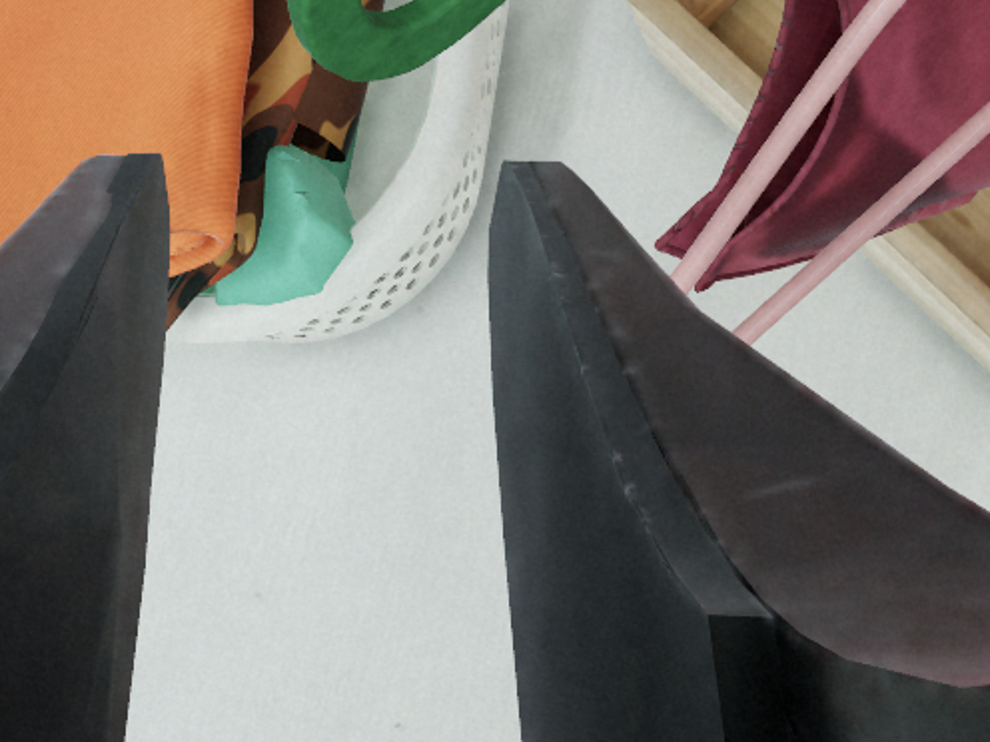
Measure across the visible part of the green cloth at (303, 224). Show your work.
Actual size ≈ 3.0 cm
Edges: (263, 206), (351, 247)
Size in the image = sqrt((351 - 263)^2 + (247 - 206)^2) = 97 px
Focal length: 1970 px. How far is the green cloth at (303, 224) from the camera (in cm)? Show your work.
Depth = focal length * actual size / size in the image = 1970 * 3.0 / 97 = 60.9 cm
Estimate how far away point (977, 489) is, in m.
0.606
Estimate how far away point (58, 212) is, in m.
0.131
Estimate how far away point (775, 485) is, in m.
0.087
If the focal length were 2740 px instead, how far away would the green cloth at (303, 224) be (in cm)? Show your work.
Depth = focal length * actual size / size in the image = 2740 * 3.0 / 97 = 84.7 cm
